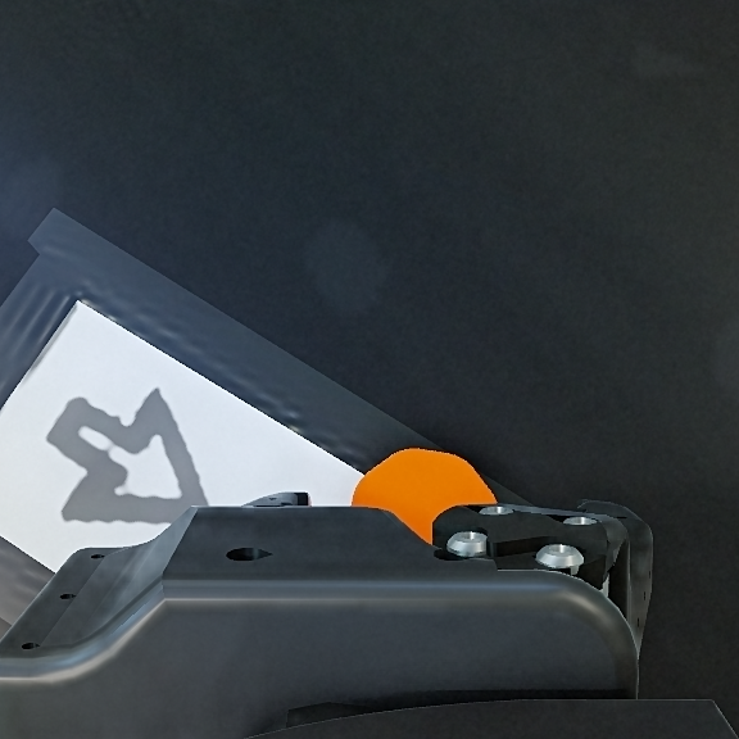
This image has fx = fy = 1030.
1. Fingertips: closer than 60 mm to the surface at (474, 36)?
No
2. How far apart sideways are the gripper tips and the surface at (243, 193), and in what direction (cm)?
Left 3.3 cm
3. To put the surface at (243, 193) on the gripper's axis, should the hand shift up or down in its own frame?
Up
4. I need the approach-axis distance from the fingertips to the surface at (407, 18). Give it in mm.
82 mm
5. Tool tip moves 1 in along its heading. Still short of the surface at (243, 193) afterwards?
Yes
